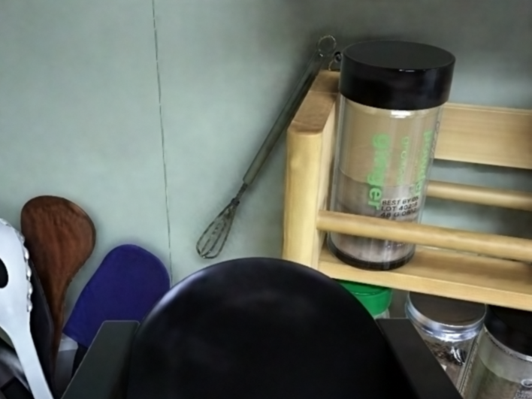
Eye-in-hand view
Would you say the hanging whisk is less than 48 centimeters from the gripper's fingertips? Yes or no?
yes
